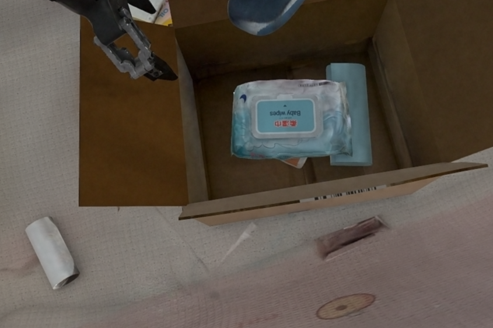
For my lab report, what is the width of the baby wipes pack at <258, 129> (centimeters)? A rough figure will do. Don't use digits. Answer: eleven centimetres
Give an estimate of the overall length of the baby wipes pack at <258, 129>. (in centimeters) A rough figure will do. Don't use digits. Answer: seventeen centimetres
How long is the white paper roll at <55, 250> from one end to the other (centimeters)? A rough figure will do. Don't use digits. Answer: eleven centimetres
